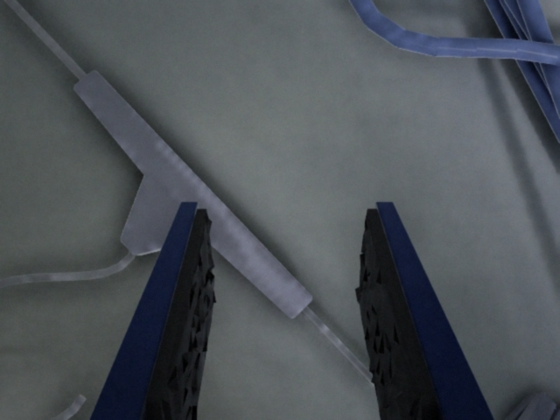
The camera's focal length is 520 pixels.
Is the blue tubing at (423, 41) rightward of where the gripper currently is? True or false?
true

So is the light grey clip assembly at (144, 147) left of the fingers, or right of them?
left

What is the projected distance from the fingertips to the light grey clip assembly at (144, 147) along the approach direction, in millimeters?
48mm

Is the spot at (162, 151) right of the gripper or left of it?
left

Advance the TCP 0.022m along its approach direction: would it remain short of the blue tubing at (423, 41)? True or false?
true

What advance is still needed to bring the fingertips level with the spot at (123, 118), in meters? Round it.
0.05m

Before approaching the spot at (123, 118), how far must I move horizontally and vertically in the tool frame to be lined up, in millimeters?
left by 49mm, then up by 12mm

